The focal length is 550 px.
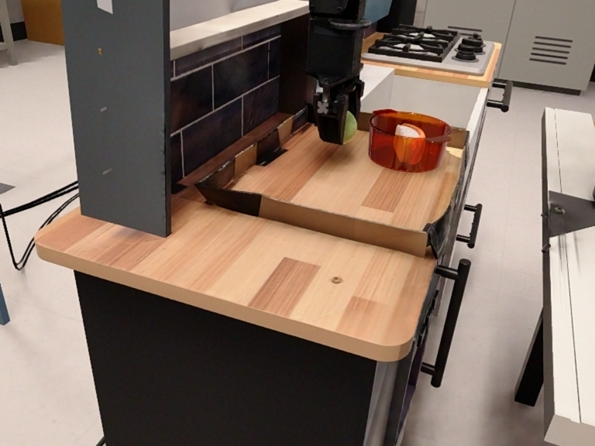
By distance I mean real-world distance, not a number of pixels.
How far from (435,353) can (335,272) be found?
0.787 meters

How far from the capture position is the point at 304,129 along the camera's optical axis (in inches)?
25.69

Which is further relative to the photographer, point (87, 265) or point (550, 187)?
point (550, 187)

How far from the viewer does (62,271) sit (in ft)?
4.190

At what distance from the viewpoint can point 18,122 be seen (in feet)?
6.938

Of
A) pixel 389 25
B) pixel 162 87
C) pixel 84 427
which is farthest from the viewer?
pixel 389 25

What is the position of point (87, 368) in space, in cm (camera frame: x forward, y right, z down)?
(101.5, -39.0, 26.9)

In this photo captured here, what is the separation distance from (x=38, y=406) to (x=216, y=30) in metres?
0.774

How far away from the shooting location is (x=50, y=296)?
3.911 ft

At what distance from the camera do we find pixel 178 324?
0.436 metres

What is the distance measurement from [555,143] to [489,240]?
0.912 metres

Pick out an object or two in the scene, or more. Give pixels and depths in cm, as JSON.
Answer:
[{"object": "clear orange pot", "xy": [438, 132], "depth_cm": 59.0}, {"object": "shallow open box", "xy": [219, 179], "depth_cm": 48.5}]

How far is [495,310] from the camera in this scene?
1.239 m

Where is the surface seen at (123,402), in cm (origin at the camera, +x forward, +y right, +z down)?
(51.4, -16.3, 16.8)

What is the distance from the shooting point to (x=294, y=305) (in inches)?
14.01

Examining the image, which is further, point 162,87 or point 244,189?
point 244,189

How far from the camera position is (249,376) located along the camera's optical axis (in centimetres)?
43.3

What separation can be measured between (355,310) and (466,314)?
940mm
